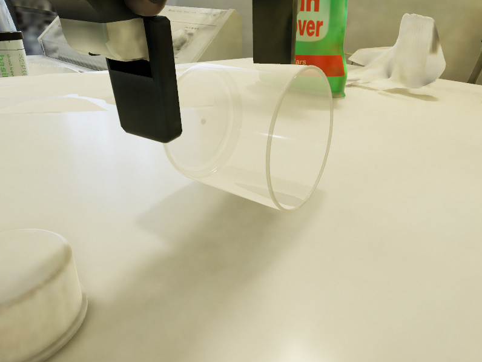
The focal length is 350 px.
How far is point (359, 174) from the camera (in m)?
0.21
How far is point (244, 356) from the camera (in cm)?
9.5
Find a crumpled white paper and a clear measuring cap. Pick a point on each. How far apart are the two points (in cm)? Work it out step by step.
Crumpled white paper: pixel (412, 54), depth ≈ 43.2 cm
Clear measuring cap: pixel (257, 119), depth ≈ 13.3 cm
Gap in the image plane ≈ 20.3 cm
Depth gap = 43.2 - 13.3 = 29.9 cm
Total distance = √(gap in the image plane² + depth gap²) = √(20.3² + 29.9²) = 36.1 cm
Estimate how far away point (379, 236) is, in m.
0.15
